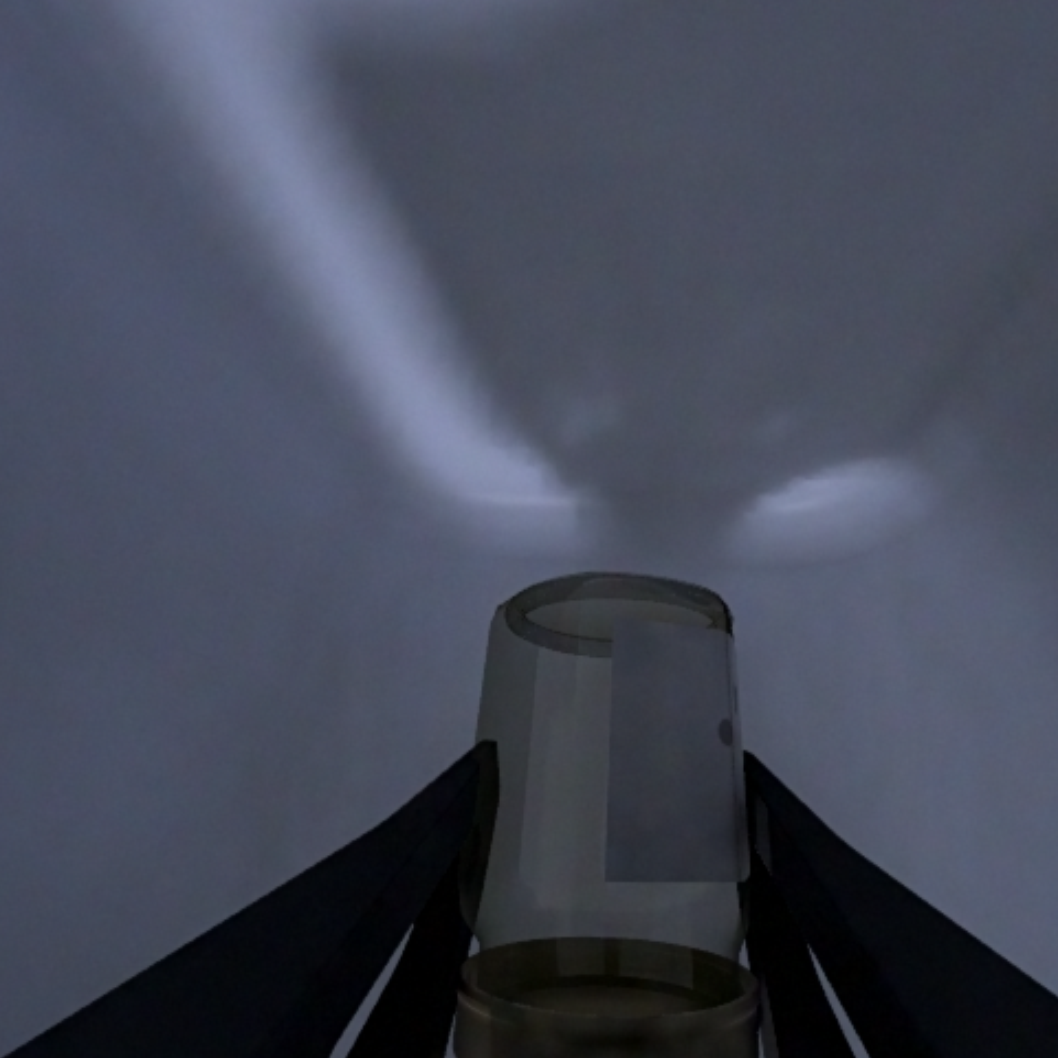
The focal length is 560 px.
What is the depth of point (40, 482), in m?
0.060
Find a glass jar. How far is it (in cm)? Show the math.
Pixel: (603, 682)
Opposite edges: (477, 794), (745, 794)
Apparent size = 745 - 477 = 268 px
Actual size ≈ 4.3 cm
Depth = focal length · actual size / apparent size = 560 · 4.3 / 268 = 9.0 cm
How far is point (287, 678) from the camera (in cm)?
10.7
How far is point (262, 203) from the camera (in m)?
0.076
